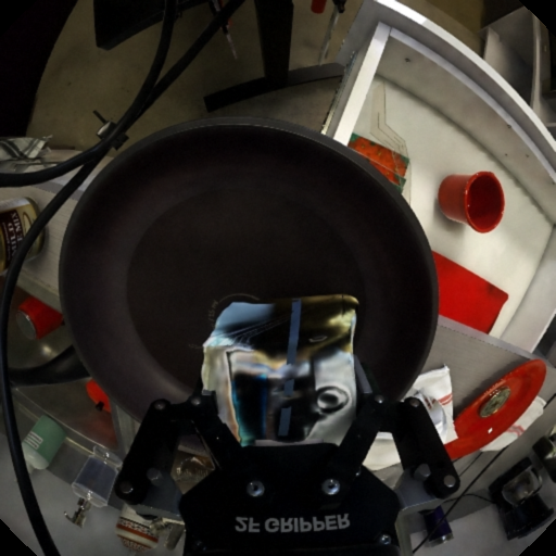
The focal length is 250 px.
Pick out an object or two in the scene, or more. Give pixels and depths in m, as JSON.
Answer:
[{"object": "clear dispenser", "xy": [98, 480], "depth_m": 0.294}, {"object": "robot desk", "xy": [272, 25], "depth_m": 0.382}, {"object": "green bottle", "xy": [50, 442], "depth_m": 0.310}, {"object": "red mug", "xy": [479, 201], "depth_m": 0.319}]

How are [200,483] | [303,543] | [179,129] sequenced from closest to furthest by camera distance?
[303,543], [200,483], [179,129]

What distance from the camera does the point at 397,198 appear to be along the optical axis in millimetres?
129

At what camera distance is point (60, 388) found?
0.422m

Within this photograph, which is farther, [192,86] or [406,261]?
[192,86]

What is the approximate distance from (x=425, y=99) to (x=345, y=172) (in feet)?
1.070

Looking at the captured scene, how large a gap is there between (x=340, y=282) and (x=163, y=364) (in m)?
0.204

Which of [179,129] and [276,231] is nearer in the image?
[179,129]

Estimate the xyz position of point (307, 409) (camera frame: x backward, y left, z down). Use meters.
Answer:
(-0.122, -0.016, 0.071)

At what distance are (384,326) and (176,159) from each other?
0.216m

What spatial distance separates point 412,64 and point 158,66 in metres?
0.331

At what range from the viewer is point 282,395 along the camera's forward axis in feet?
0.398

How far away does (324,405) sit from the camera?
122 mm

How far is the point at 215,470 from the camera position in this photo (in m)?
0.078

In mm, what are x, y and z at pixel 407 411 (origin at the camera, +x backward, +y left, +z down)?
(-102, -64, 66)

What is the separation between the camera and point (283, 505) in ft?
0.211

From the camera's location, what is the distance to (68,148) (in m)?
0.832

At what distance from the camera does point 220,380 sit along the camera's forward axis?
122 millimetres
